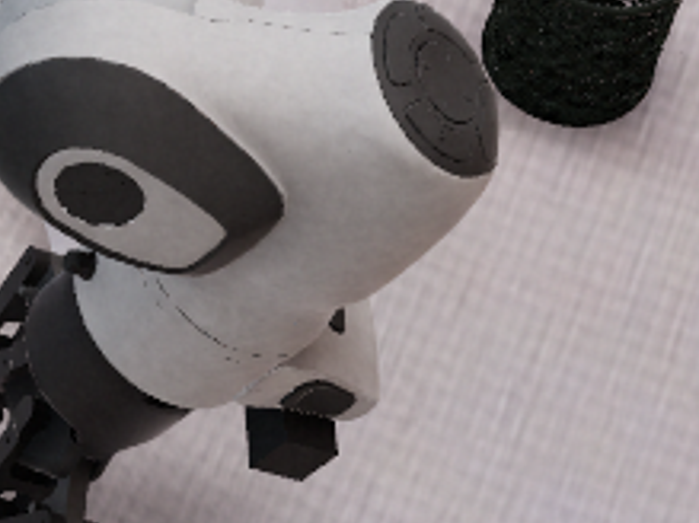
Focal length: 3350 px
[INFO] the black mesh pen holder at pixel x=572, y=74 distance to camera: 1.592 m
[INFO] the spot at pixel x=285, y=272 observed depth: 1.203 m
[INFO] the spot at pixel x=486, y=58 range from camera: 1.592 m
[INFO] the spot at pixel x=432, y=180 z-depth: 1.167 m
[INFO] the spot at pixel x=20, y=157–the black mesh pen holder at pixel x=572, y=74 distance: 0.488 m
